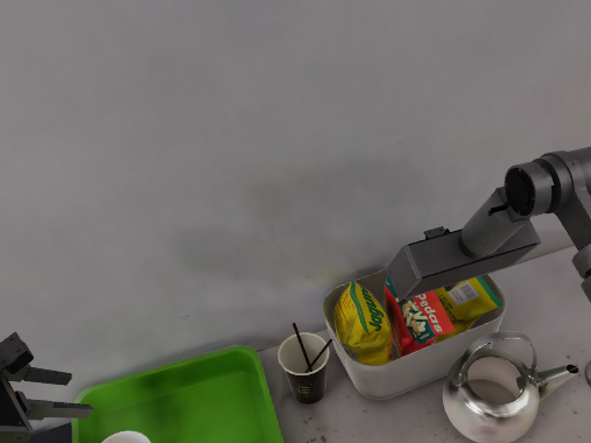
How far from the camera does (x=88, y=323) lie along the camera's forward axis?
0.872 metres

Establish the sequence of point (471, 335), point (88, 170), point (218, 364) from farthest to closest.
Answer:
point (218, 364), point (471, 335), point (88, 170)

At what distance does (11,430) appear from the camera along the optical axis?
1.690ft

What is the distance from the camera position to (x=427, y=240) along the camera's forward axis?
71.1 centimetres

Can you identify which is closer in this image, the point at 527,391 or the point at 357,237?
the point at 527,391

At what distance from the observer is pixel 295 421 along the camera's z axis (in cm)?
91.6

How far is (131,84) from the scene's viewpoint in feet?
2.227

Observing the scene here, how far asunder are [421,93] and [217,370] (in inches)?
20.07

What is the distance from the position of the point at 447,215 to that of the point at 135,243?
46.3cm

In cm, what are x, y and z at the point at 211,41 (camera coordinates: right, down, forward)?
(-8.9, -19.1, 67.7)

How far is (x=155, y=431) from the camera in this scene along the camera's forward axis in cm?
92.2

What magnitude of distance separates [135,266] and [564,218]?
527 mm

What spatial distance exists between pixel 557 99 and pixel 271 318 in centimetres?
52.7

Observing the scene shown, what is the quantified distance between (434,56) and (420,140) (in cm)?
12.0

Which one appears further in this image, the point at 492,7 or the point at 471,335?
the point at 471,335

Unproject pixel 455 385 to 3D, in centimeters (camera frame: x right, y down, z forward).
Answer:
(21.3, 21.8, 83.6)

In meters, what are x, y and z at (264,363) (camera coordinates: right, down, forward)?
(-0.050, 0.224, 0.998)

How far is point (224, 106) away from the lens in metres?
0.730

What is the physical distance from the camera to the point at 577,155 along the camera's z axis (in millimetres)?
589

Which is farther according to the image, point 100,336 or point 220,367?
point 220,367

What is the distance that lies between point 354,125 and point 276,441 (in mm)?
432

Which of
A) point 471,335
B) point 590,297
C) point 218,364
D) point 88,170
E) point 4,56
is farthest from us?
point 218,364

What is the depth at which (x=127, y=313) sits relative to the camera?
88.3cm
